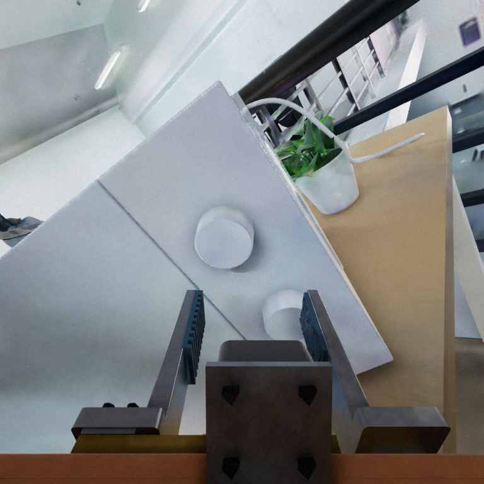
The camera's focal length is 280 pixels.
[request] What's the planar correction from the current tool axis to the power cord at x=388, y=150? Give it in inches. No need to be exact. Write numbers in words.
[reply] Nine inches right, then one inch up
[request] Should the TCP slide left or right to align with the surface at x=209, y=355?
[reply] Left
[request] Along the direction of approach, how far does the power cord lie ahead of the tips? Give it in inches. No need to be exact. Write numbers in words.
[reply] Thirteen inches
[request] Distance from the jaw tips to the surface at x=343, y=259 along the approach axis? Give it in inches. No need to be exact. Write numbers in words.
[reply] Nine inches
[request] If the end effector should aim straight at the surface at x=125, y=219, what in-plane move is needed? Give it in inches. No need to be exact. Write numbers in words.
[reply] Three inches left, then one inch up
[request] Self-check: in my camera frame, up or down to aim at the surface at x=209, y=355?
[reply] Down
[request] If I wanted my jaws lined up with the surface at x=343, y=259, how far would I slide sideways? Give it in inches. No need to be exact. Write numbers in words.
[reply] Five inches right
